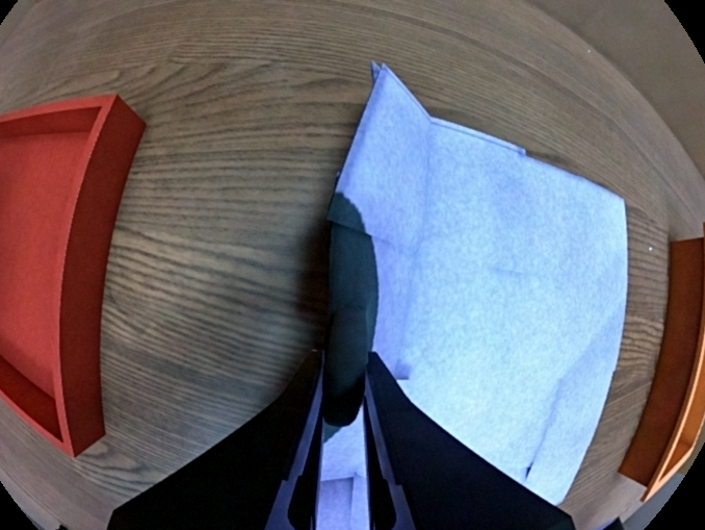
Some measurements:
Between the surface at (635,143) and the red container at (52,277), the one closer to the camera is the red container at (52,277).
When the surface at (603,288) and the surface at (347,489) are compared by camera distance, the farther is the surface at (603,288).
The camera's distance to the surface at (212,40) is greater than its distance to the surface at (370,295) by 0.039 m.
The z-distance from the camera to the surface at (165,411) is 0.129 m.
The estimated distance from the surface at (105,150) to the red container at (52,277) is 0.103 m.
